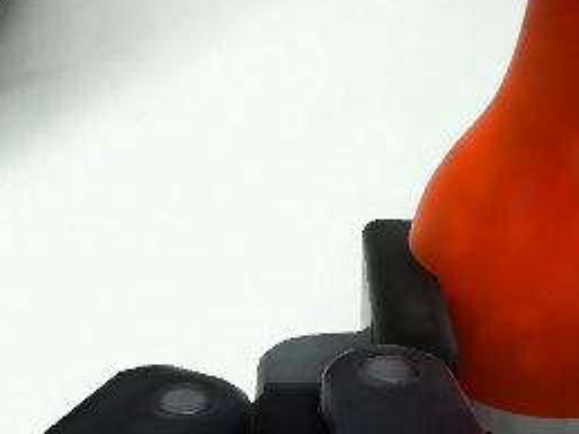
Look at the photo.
Kindly provide the distance between the red bottle near (573, 397) and the surface at (110, 206). Roughly is fine. -> 19 centimetres
How far does the camera sit from the red bottle near (573, 397)? Roughly is fine. -> 15 centimetres
Please identify which of the surface at (83, 124) and the surface at (311, 383) is nearest the camera. -> the surface at (311, 383)
Find the depth of the surface at (495, 224). Roughly is fine. -> 14 centimetres
Checking: how far is the surface at (546, 338) from my camera right now? Roughly is fine. -> 15 centimetres
What's the camera depth reading for the surface at (209, 392)? Roughly is fine. -> 12 centimetres
What's the camera depth reading for the surface at (110, 206)? Roughly is fine. -> 32 centimetres
